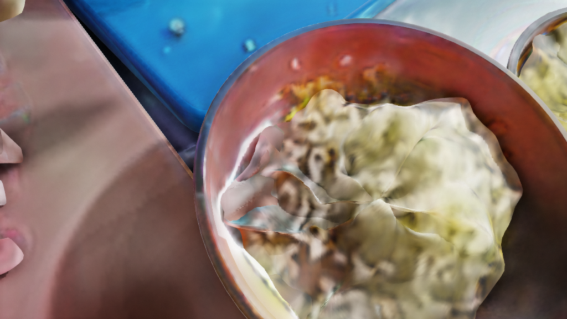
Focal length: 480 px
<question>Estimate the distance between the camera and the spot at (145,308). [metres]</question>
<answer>Approx. 0.209m.</answer>
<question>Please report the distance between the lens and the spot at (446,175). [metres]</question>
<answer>Approx. 0.225m.</answer>
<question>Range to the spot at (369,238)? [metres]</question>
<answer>Approx. 0.220m.</answer>
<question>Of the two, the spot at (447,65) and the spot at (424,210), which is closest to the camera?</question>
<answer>The spot at (424,210).</answer>
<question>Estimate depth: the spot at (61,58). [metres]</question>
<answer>Approx. 0.260m.</answer>
